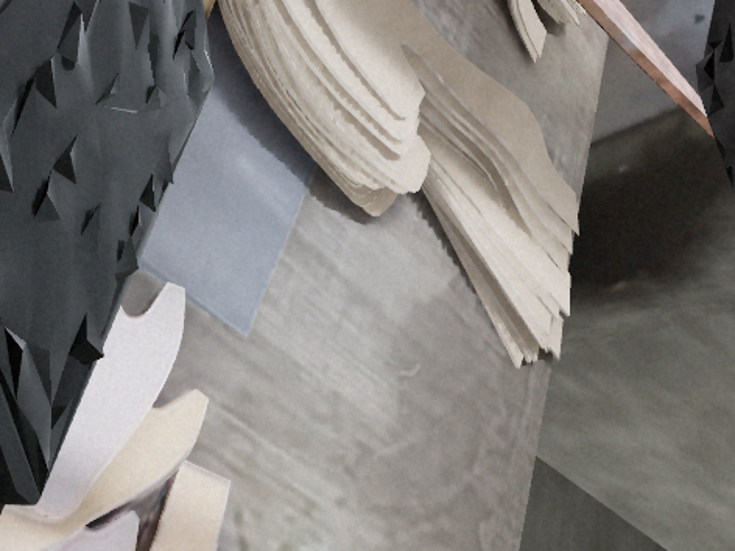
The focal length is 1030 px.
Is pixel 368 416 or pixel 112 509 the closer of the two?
pixel 112 509

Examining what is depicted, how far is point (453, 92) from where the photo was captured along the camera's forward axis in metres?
0.504

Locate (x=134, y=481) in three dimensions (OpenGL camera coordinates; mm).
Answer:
(-81, -72, -362)

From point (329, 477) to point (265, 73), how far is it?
0.562ft

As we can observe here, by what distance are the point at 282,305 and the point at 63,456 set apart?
0.416 feet

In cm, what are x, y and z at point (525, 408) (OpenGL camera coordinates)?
(8.5, -7.2, -54.8)

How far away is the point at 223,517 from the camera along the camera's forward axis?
1.246 ft

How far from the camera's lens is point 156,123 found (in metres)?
0.079

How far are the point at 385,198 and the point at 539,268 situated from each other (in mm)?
110

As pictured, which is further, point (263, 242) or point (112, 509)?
point (263, 242)

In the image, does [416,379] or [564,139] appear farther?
[564,139]

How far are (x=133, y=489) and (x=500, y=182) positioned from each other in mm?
263

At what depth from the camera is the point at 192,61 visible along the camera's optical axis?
8.9 centimetres

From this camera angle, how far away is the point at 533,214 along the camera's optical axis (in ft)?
1.820

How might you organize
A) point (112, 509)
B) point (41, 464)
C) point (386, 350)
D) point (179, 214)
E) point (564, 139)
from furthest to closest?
point (564, 139)
point (386, 350)
point (179, 214)
point (112, 509)
point (41, 464)

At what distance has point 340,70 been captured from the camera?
1.455 feet

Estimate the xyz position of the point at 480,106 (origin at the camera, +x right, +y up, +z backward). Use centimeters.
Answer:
(5.6, 8.4, -51.2)

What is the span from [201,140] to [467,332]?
177 millimetres

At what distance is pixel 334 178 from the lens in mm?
468

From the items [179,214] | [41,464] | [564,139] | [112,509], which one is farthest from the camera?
[564,139]

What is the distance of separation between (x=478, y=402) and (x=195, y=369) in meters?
0.176

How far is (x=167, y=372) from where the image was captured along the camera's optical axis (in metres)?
0.379

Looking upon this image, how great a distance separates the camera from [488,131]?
517 mm
